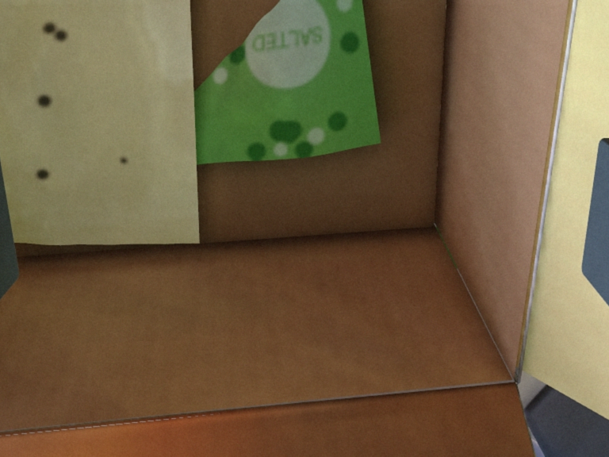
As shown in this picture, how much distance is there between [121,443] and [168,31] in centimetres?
15.3

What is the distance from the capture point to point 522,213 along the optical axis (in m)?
0.24

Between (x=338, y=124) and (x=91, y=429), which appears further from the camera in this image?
(x=338, y=124)

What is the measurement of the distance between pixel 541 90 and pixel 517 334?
0.280ft

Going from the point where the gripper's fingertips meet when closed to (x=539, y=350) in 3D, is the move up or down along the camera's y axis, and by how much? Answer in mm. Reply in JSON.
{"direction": "down", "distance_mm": 49}

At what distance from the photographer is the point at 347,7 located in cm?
29.2

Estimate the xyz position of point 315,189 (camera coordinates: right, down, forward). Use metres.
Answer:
(0.005, -0.018, 0.337)

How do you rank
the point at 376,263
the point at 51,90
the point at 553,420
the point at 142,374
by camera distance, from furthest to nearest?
the point at 553,420, the point at 376,263, the point at 51,90, the point at 142,374

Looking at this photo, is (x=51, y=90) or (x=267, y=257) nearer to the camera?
(x=51, y=90)

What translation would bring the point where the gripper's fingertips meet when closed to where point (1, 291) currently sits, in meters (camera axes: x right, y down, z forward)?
(-0.039, 0.015, -0.014)

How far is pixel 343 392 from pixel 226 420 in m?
0.04

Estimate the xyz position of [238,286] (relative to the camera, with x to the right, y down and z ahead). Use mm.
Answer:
(-28, 25, 317)

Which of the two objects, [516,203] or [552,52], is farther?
[516,203]

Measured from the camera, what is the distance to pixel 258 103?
0.31 meters

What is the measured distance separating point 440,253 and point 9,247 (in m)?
0.26

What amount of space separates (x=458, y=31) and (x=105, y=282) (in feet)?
0.59

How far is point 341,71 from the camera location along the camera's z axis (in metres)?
0.30

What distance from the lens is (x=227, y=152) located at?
0.32 metres

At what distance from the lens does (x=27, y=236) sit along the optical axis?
325 millimetres

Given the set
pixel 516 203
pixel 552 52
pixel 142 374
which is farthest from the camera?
pixel 142 374

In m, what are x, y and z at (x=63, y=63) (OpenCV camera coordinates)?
(-0.092, -0.063, 0.290)

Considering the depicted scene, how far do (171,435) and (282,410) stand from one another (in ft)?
0.12

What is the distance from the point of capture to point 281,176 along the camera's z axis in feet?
1.09

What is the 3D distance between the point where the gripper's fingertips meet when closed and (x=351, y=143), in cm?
20.2

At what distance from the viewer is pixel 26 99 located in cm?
29.4

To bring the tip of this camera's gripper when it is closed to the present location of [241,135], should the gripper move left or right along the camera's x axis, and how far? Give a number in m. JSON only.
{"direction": "left", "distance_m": 0.026}

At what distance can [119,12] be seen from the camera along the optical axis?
28.3 centimetres
